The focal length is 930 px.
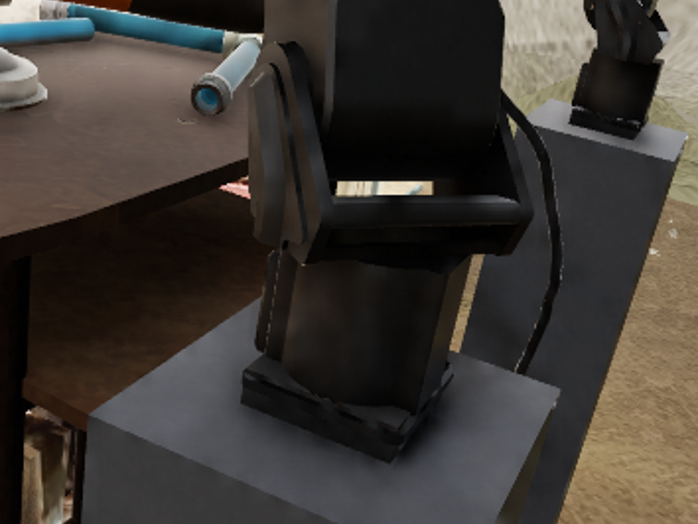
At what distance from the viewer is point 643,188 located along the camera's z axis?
32.85 inches

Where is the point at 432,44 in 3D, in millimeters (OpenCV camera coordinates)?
(27, -71, 308)

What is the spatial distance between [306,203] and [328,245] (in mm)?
16

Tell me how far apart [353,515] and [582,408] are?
666 millimetres

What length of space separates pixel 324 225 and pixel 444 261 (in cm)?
5.5

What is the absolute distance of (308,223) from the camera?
0.958 feet

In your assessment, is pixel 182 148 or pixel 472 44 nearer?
pixel 472 44

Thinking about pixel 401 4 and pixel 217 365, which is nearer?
pixel 401 4

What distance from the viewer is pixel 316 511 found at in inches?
11.63

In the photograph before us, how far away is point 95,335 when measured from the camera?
58.2 centimetres

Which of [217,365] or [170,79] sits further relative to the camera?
[170,79]

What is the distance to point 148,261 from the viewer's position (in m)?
0.70

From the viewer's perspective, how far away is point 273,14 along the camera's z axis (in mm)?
326

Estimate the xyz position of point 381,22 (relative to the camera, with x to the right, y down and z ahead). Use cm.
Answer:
(1.0, -7.6, 29.8)

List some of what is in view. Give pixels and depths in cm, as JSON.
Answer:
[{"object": "black power cord", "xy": [553, 207], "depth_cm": 59.5}, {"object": "white lamp holder", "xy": [0, 83], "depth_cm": 61.2}]

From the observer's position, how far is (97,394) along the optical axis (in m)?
0.52

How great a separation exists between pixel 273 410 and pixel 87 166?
10.50 inches

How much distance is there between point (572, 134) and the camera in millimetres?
846
